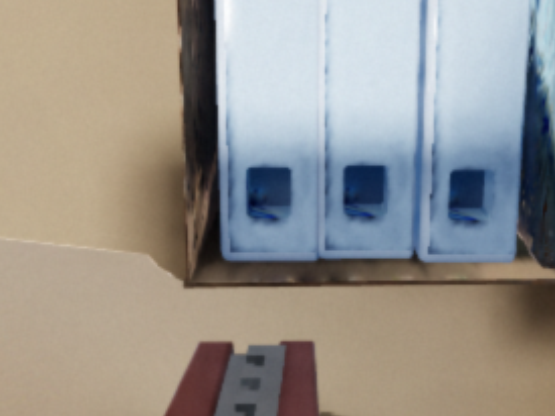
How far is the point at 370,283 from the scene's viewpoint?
0.145m

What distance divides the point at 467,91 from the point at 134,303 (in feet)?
0.517

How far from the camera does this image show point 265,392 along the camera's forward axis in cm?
6.8

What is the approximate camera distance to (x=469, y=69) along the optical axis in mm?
134

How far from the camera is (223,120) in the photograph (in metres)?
0.140

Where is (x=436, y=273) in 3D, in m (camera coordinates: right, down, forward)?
(0.034, 0.014, 0.147)

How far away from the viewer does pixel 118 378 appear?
0.263 meters

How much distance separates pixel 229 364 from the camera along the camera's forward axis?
75 mm

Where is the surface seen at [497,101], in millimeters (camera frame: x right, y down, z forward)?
(46, -22, 136)

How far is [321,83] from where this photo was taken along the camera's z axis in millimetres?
137

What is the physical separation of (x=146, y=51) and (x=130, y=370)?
6.33 inches

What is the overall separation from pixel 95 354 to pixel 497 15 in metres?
0.191

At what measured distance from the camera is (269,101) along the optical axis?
0.454 feet
